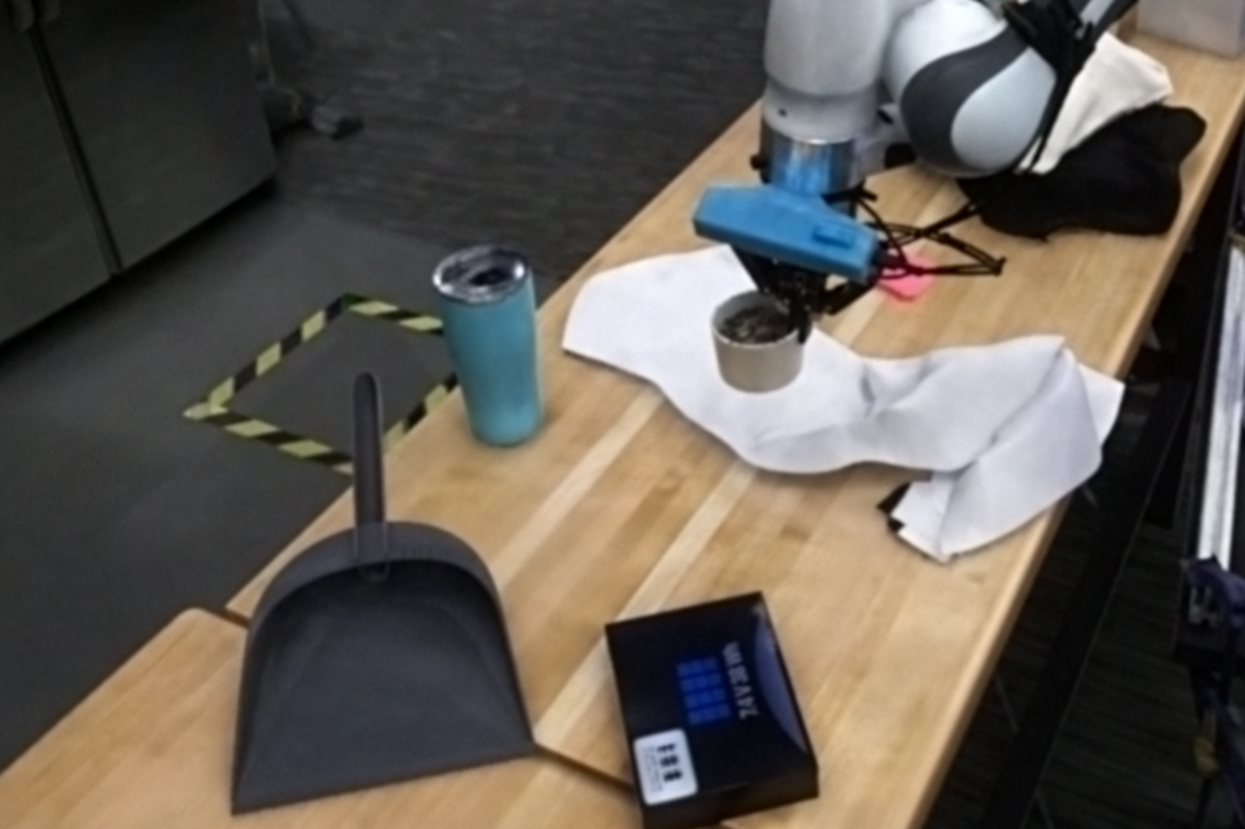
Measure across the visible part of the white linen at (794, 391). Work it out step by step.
Real span ≈ 55.7 cm
Opposite edges: (564, 329), (1091, 473)
Apparent span = √((1091 − 564)² + (473 − 329)²) = 546 px
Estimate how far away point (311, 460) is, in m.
2.836
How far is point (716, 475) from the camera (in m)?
1.315
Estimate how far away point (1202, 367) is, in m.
2.447
